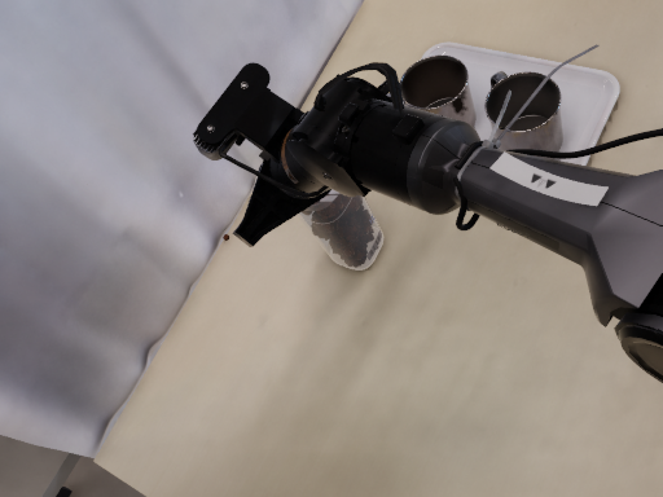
How far is the point at [320, 445] located from the point at [124, 331], in m? No need to be exact.
0.28
How far into the scene is the point at [310, 297], counting from the camera, in m? No need to be exact.
0.88
Of the point at [642, 348] and the point at [124, 331], which lies nearer to the camera?
point at [642, 348]
What distance separates the point at [77, 290] from the camera, in m? No need to be exact.
0.80
need distance the point at [310, 297] to the point at [77, 290]
[m] No need to be exact.
0.27
What depth would a depth sensor at the camera report for the point at [540, 378], in m? No need to be exact.
0.75
What's the as-the-crow-flies distance from the point at [540, 378] to the point at [281, 419], in m? No need to be exact.
0.29
